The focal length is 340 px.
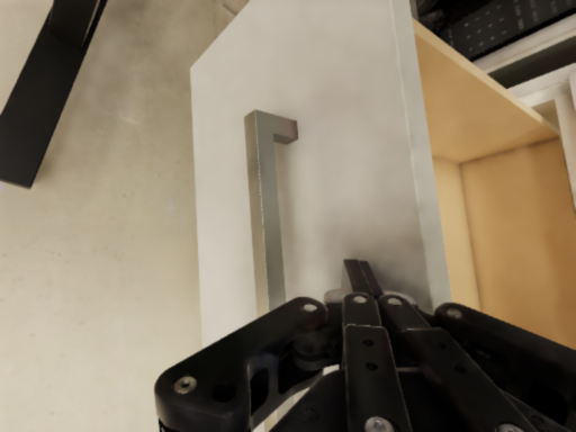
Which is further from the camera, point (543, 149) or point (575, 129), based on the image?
point (543, 149)

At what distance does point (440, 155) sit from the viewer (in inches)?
21.97

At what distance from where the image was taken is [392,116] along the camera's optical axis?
16.0 cm

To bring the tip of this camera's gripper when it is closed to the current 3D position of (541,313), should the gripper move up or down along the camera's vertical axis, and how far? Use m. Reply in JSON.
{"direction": "down", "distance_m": 0.116}

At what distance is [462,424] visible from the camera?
71 mm

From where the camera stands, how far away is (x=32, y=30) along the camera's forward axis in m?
0.637

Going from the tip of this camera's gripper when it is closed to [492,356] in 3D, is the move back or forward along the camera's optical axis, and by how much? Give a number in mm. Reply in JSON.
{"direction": "back", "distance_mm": 57}

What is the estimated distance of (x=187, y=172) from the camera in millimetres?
795

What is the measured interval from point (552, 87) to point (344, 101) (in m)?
0.413

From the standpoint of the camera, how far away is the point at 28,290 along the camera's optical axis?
0.576 m

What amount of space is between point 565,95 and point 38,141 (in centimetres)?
75.4

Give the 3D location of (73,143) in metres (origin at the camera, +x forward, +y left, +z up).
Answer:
(0.653, 0.411, 0.139)

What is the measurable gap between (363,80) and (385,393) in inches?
5.78

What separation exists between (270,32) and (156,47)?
26.97 inches

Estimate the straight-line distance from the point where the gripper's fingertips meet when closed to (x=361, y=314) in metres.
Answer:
0.057

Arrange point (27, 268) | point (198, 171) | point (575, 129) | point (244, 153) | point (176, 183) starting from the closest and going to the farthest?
1. point (244, 153)
2. point (198, 171)
3. point (575, 129)
4. point (27, 268)
5. point (176, 183)

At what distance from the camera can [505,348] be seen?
0.327 feet

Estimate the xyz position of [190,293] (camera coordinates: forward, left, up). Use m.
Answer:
(0.755, 0.216, -0.171)

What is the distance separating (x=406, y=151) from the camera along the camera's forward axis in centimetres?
15.3

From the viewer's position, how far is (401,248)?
0.154 meters

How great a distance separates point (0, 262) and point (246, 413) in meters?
0.668

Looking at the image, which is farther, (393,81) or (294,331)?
(393,81)

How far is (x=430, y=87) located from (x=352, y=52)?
18.0 centimetres

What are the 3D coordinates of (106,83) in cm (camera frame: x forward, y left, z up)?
(70.9, 37.8, 27.5)

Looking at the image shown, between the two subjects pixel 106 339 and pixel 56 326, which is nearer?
pixel 56 326

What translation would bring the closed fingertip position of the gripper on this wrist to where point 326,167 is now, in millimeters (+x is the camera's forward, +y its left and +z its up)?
(24, 10, 58)

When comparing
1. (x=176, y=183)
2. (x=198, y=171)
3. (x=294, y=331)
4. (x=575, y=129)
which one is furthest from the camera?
(x=176, y=183)
